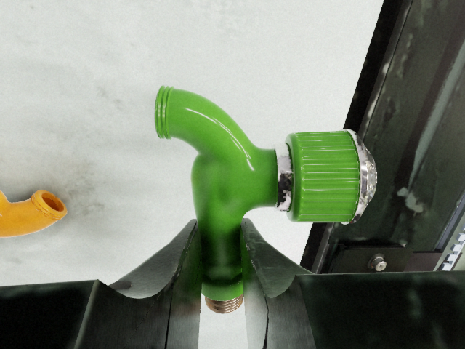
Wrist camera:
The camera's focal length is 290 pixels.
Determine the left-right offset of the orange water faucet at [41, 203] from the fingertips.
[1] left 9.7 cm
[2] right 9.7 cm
1
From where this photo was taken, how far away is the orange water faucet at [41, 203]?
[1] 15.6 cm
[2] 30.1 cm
1
